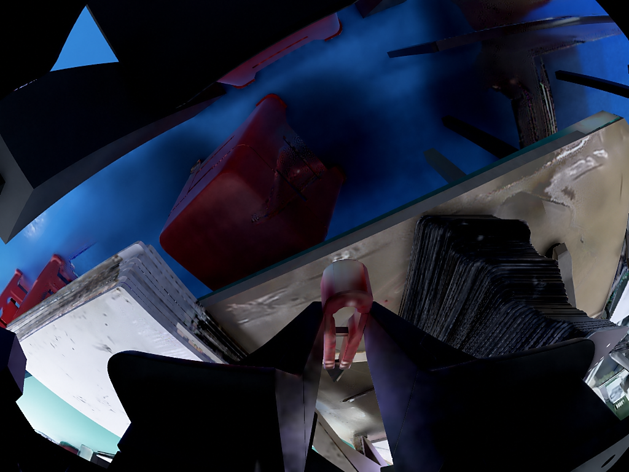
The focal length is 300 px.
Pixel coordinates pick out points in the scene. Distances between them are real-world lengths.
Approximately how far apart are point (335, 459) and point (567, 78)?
1.27m

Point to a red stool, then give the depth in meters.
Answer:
[239,201], 0.528 meters

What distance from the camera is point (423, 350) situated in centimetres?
6.3

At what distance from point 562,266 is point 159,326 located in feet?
1.17

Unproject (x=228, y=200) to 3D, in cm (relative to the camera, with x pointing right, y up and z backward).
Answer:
(-16.0, 6.5, -52.8)

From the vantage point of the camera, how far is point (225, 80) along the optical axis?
592 millimetres

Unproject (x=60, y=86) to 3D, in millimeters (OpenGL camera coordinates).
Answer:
(-329, 194, -246)

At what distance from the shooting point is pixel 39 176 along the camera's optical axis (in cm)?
20.3

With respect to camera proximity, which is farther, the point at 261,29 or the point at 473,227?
the point at 261,29

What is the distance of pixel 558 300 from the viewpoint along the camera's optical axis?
144 millimetres

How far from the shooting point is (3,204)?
20.0 cm

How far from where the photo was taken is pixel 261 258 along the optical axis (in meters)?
0.60

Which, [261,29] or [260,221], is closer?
[261,29]

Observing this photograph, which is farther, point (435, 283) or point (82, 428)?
point (82, 428)

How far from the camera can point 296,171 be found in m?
0.70

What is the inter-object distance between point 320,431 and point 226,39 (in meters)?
0.51

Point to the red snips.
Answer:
(347, 286)

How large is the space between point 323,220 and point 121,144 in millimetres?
457

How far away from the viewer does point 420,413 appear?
53 millimetres

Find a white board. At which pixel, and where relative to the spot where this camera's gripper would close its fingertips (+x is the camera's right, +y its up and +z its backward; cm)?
[48,316], offset (-31.8, -6.3, -12.6)
